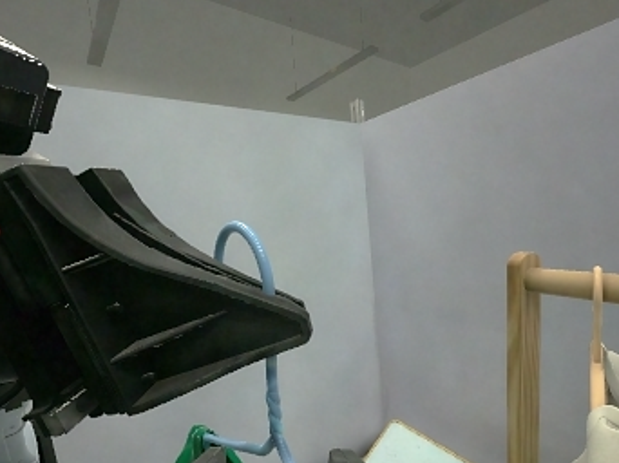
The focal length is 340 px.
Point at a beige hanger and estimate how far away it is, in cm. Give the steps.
Pixel: (598, 368)
Opposite edges: (599, 266), (599, 406)
Apparent size = 406 - 266 = 140 px
Real size ≈ 14.0 cm
Distance = focal length · real size / apparent size = 340 · 14.0 / 140 = 34.0 cm
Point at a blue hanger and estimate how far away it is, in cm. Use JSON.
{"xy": [274, 420], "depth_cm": 15.0}
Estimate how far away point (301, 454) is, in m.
0.85
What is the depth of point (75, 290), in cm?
12.6
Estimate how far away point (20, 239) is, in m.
0.12
